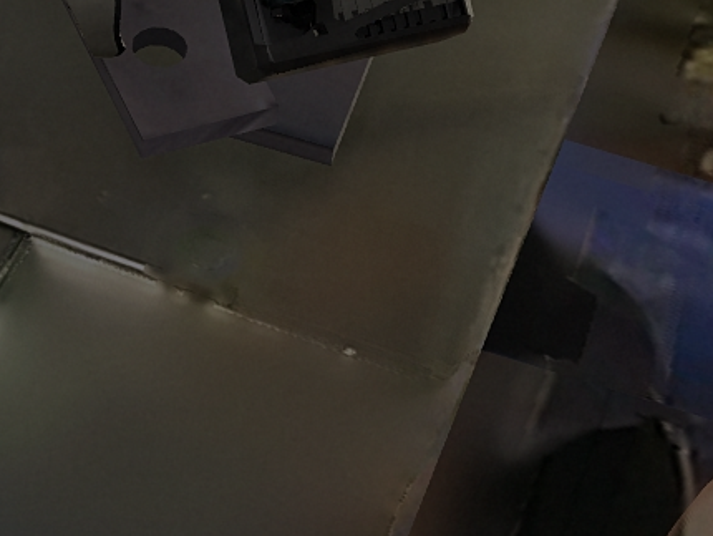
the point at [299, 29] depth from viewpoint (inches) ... 26
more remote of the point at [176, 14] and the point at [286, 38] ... point at [176, 14]
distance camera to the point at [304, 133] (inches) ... 32
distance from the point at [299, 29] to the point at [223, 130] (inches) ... 5
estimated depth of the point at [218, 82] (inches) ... 31
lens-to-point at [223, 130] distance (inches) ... 31
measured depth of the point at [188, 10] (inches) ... 32
